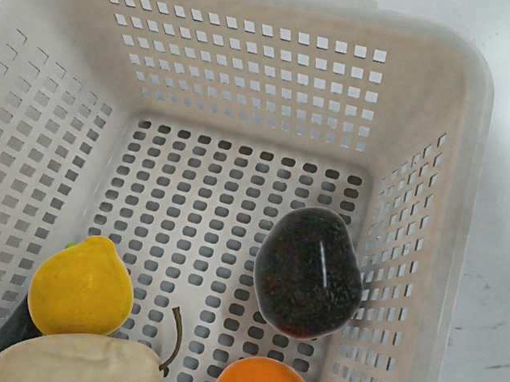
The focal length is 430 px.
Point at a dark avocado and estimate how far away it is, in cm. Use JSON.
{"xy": [298, 282], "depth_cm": 21.1}
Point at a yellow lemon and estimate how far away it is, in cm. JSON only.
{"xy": [104, 290], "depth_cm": 22.7}
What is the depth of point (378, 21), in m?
0.204
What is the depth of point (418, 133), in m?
0.229
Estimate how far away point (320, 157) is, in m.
0.294
